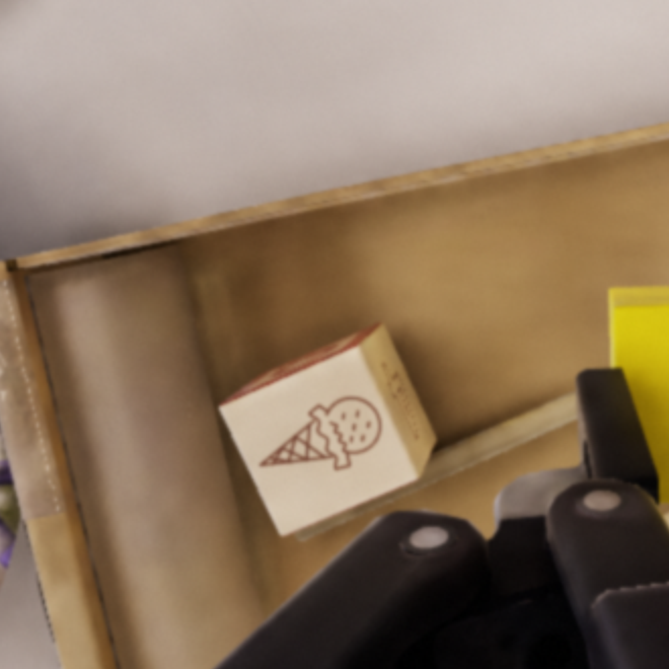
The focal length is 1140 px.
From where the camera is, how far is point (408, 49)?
23.0 centimetres

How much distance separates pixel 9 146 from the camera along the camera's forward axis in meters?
0.248

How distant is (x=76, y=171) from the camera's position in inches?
9.69

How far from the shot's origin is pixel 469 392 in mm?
236

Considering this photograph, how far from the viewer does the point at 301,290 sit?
23.9 cm

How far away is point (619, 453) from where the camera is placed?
0.134 meters

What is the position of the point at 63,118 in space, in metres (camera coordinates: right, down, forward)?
(-0.055, -0.045, 0.245)

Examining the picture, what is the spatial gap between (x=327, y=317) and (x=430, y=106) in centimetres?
4.8

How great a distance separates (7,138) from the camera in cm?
24.8

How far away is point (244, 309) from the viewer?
24.2 centimetres

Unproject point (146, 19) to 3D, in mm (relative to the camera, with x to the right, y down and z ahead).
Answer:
(-38, -64, 239)

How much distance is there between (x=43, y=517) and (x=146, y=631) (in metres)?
0.031
